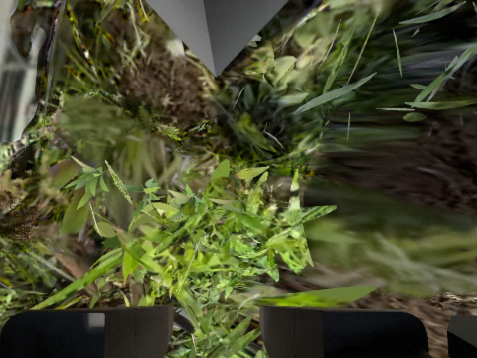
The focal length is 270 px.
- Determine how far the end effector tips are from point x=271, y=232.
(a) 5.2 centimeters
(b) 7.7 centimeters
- (b) 7.7 centimeters
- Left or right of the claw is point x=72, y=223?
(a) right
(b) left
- (b) left
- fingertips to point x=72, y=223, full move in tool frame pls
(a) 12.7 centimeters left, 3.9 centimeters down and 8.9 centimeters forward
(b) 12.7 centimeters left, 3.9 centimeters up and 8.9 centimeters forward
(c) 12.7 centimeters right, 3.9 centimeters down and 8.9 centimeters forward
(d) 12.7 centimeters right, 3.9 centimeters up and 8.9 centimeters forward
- (b) 12.7 centimeters left, 3.9 centimeters up and 8.9 centimeters forward
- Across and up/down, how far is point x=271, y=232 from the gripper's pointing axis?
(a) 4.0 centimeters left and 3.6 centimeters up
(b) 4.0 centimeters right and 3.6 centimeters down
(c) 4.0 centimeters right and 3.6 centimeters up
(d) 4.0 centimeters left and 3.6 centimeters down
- (c) 4.0 centimeters right and 3.6 centimeters up
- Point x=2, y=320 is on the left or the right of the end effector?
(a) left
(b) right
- (a) left
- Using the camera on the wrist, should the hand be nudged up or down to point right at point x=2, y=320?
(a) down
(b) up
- (a) down
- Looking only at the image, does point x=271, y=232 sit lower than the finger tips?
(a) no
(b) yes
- (a) no
